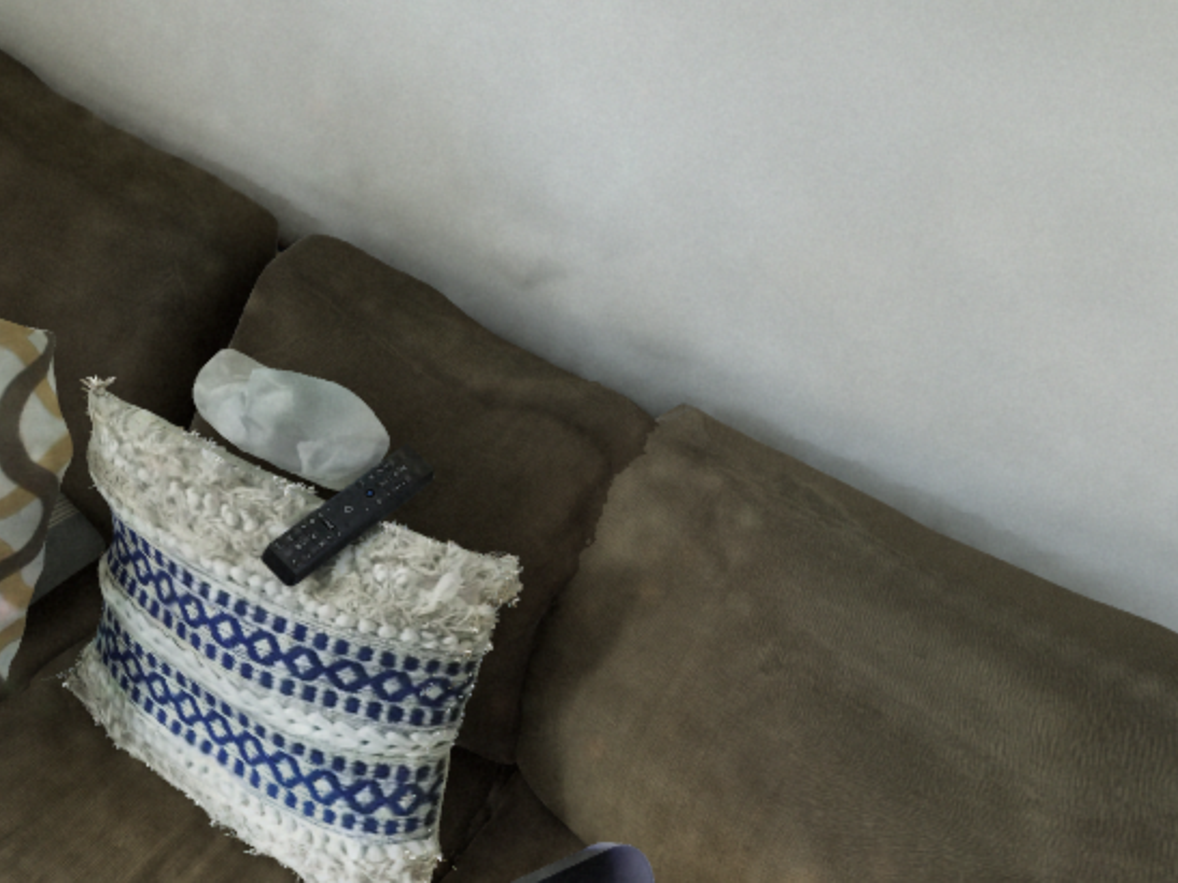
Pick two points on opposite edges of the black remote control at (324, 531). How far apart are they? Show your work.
Real size ≈ 18.1 cm
Opposite edges: (271, 572), (423, 458)
Size in pixels = √((423 − 271)² + (572 − 458)²) = 190 px
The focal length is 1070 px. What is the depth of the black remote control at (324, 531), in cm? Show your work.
Distance = focal length × real size / size in pixels = 1070 × 18.1 / 190 = 101.9 cm
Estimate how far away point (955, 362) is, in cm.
106.6
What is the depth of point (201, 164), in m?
1.434
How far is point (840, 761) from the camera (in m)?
1.022
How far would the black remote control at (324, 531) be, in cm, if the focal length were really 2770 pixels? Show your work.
Distance = focal length × real size / size in pixels = 2770 × 18.1 / 190 = 263.9 cm
